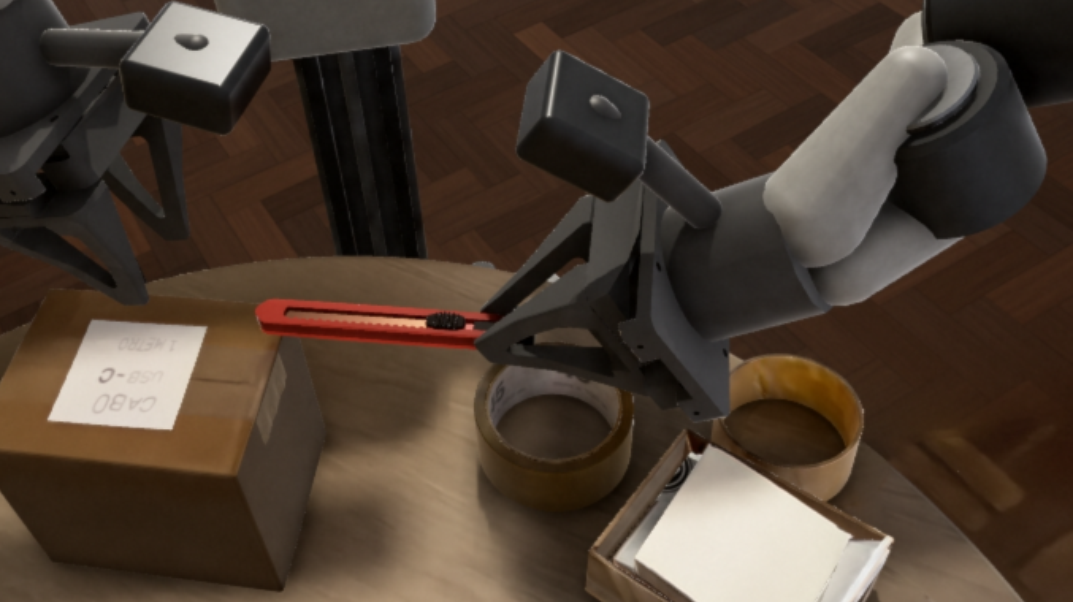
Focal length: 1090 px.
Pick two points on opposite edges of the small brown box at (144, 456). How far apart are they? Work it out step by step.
Physical size ≈ 16.4 cm
Edges: (129, 571), (166, 296)
Apparent size = √((166 − 129)² + (571 − 296)²) = 277 px
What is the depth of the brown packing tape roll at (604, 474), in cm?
62.9
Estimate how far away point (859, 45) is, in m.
2.07
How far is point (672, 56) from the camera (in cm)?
211.0
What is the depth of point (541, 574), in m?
0.62
